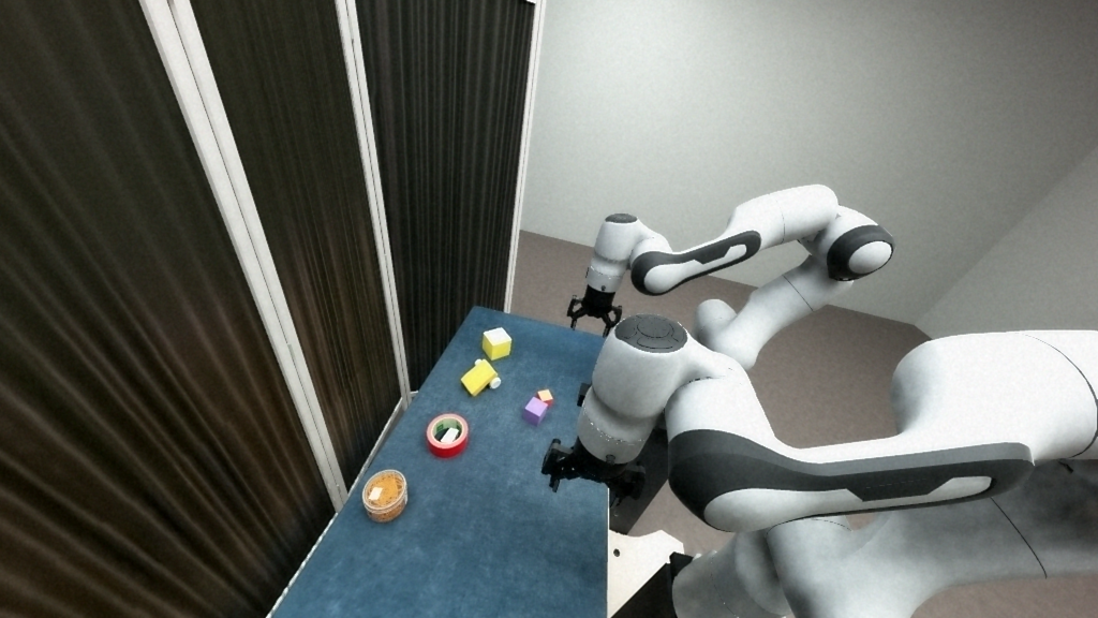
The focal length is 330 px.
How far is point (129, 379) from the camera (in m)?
0.524
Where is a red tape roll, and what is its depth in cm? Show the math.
Position in the image: (457, 420)
Endpoints: (447, 414), (447, 458)
Span in the image = 458 - 414 = 44 px
Real span ≈ 10.9 cm
Distance from the camera = focal length × real span / span in the image = 330 × 10.9 / 44 = 81.8 cm
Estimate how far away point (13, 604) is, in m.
0.462
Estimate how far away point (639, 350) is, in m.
0.315
